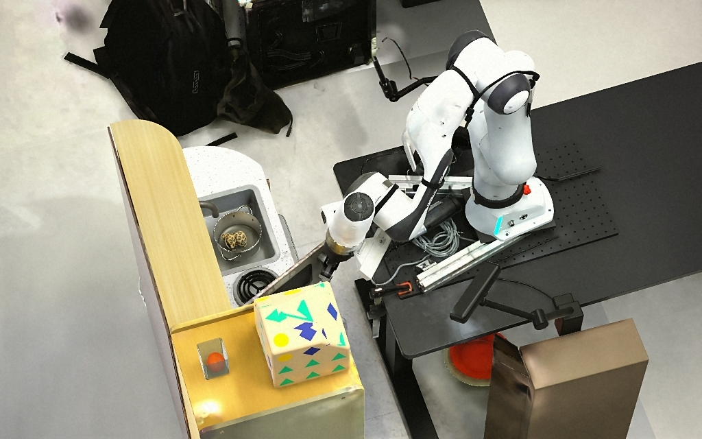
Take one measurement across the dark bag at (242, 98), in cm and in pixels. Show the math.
True span ≈ 17.6 cm
Opposite edges: (217, 116), (263, 84)
Apparent span = √((263 - 217)² + (116 - 84)²) = 56 px
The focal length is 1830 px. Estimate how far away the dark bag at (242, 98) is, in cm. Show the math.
Distance = focal length × true span / apparent span = 1830 × 17.6 / 56 = 575.1 cm
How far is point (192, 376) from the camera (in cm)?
417.1
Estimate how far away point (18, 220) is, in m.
5.57
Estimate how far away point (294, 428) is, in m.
4.21
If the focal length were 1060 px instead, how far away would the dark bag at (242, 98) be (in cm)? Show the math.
Distance = focal length × true span / apparent span = 1060 × 17.6 / 56 = 333.1 cm
